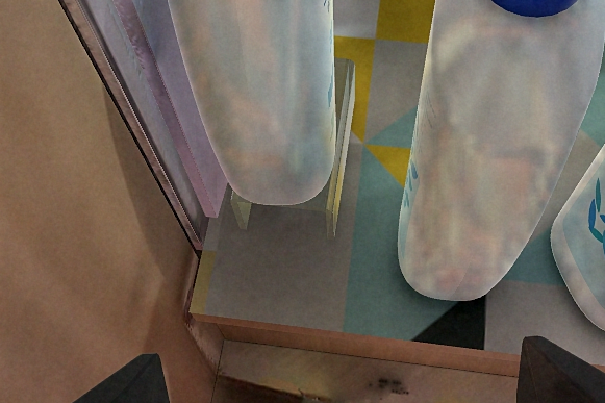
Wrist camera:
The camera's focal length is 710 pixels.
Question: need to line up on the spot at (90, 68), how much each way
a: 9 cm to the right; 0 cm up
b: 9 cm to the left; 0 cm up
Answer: b: 9 cm to the left; 0 cm up

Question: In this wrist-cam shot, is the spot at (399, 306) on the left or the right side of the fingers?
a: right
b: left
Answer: a: right

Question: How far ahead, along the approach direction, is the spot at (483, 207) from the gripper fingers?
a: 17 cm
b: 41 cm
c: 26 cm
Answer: a: 17 cm

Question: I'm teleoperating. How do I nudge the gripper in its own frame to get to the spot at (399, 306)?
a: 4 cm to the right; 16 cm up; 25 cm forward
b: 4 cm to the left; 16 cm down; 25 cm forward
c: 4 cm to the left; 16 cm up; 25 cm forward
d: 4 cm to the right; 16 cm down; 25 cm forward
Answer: d: 4 cm to the right; 16 cm down; 25 cm forward

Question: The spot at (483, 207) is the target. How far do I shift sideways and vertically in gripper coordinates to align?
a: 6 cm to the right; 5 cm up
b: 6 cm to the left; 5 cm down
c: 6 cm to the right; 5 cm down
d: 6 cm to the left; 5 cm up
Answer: c: 6 cm to the right; 5 cm down

